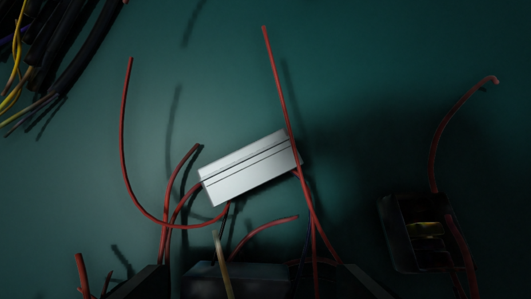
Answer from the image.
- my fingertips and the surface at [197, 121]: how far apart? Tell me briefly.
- 86 millimeters away.
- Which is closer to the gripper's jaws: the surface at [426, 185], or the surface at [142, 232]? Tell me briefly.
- closer: the surface at [142, 232]
